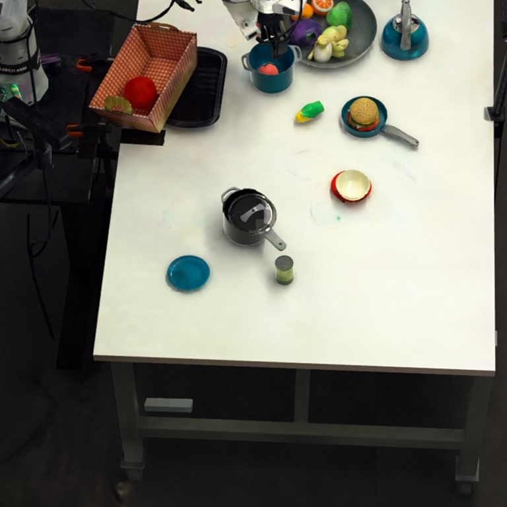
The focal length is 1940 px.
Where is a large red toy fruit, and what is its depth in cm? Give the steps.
Pixel: (142, 96)
Opposite edges: (130, 79), (151, 105)
Size in pixels = √((151 - 130)² + (105 - 79)²) = 33 px
Real size ≈ 8.1 cm
Depth = focal length × real size / size in pixels = 1940 × 8.1 / 33 = 476.2 cm
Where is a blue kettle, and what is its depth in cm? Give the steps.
Pixel: (403, 41)
Opposite edges: (391, 58), (419, 17)
Size in pixels = √((419 - 391)² + (58 - 17)²) = 50 px
Real size ≈ 12.1 cm
Depth = focal length × real size / size in pixels = 1940 × 12.1 / 50 = 469.5 cm
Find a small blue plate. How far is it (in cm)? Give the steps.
Pixel: (177, 270)
Opposite edges: (167, 272), (209, 272)
Size in pixels = 209 - 167 = 42 px
Real size ≈ 9.9 cm
Depth = focal length × real size / size in pixels = 1940 × 9.9 / 42 = 457.3 cm
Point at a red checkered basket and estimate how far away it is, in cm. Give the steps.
Pixel: (179, 57)
Opposite edges: (120, 125), (175, 27)
Size in pixels = √((175 - 120)² + (125 - 27)²) = 112 px
Real size ≈ 27.8 cm
Depth = focal length × real size / size in pixels = 1940 × 27.8 / 112 = 481.5 cm
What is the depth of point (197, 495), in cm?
503.6
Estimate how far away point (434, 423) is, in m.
5.141
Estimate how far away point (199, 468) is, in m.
5.080
